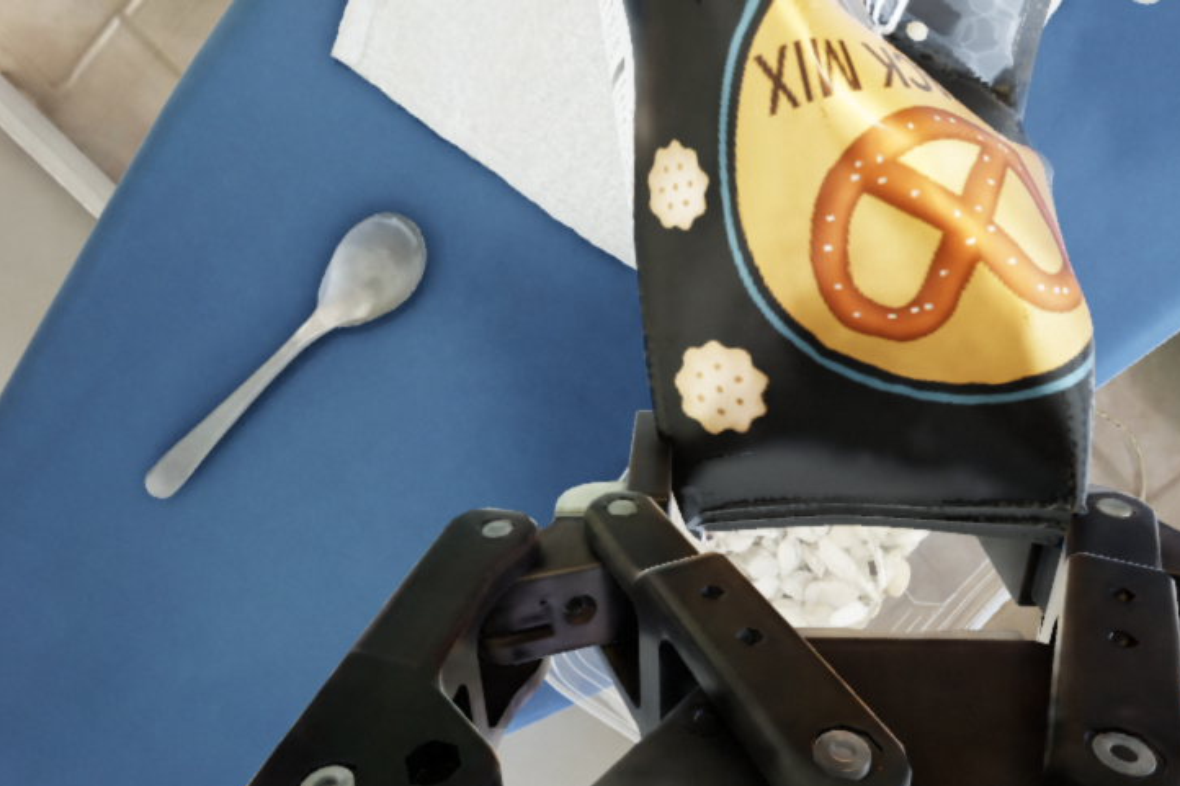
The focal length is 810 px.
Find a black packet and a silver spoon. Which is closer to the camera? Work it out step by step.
Black packet: at (894, 214), depth ≈ 11.5 cm
Silver spoon: at (381, 270), depth ≈ 33.8 cm
Depths: 11.5 < 33.8
Answer: black packet
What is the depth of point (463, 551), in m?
0.11
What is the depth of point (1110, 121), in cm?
31.6
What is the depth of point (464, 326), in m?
0.34
